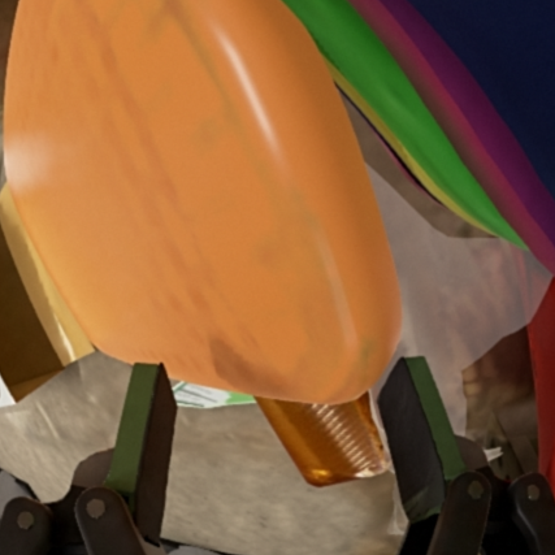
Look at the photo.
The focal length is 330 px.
**Depth reading at the orange slab at (x=165, y=235), in centimetres? Use a full sentence.**
The estimated depth of the orange slab at (x=165, y=235) from the camera is 8.9 cm.

**Depth reading at pixel (x=400, y=485), in centimetres? Use a full sentence.**
The estimated depth of pixel (x=400, y=485) from the camera is 7.9 cm.

**Depth reading at pixel (x=432, y=429), in centimetres? Use a full sentence.**
The estimated depth of pixel (x=432, y=429) from the camera is 7.3 cm.

**Depth reading at pixel (x=263, y=30), in centimetres? Use a full sentence.**
The estimated depth of pixel (x=263, y=30) from the camera is 4.9 cm.

**Depth reading at pixel (x=384, y=416), in centimetres? Use a full sentence.**
The estimated depth of pixel (x=384, y=416) from the camera is 9.8 cm.

**Depth reading at pixel (x=342, y=293), in centimetres? Use a full sentence.**
The estimated depth of pixel (x=342, y=293) from the camera is 6.7 cm.

